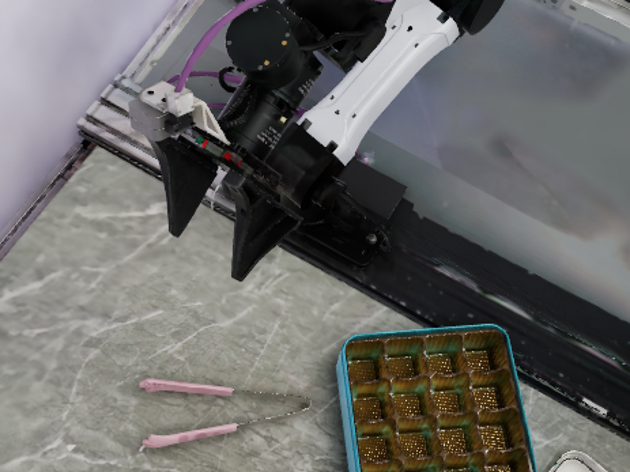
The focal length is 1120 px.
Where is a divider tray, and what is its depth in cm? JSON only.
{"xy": [417, 408], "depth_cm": 121.5}
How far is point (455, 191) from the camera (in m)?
1.362
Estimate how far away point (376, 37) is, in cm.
100.3
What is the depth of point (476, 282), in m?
1.299
